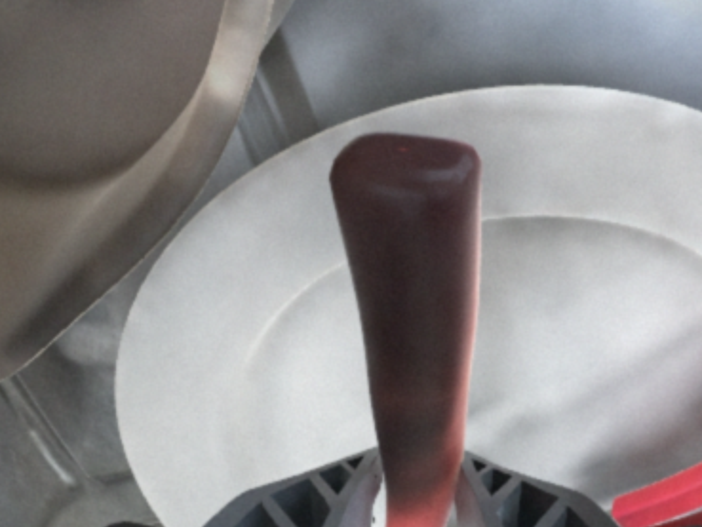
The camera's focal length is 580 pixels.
Q1. distance the red handled fork @ [383, 181] and the point at [565, 427]
Reply in plain English.
A1. As the crow flies, the red handled fork @ [383, 181] to the point at [565, 427] is 143 millimetres.

Q2. does the red handled fork @ [383, 181] exceed 89 millimetres in distance from the camera
(yes/no)
A2. No

Q3. I need the actual distance from the point at [526, 358] to the point at [605, 48], not the on-screen one. Reply in plain English.
A3. As the crow flies, the point at [526, 358] to the point at [605, 48] is 87 millimetres.

Q4. How far is the point at [565, 156] from me, looking through this camera? Reply in plain English.
A4. Seen from the camera, the point at [565, 156] lies at a depth of 105 millimetres.

Q5. Calculate the distance from the point at [375, 299] to the point at [147, 470]. Reply in plain English.
A5. The point at [375, 299] and the point at [147, 470] are 133 millimetres apart.

Q6. Straight-line distance, the point at [179, 491] to the point at [565, 156]? Reply in plain English.
A6. The point at [565, 156] lies at a distance from the point at [179, 491] of about 150 millimetres.

Q7. The point at [179, 491]: less than 84 millimetres from camera? (yes/no)
A7. No

Q8. Camera-wise, the point at [147, 470] or the point at [375, 299], which is closer? Reply in plain English.
A8. Between the point at [147, 470] and the point at [375, 299], the lens is nearest to the point at [375, 299].

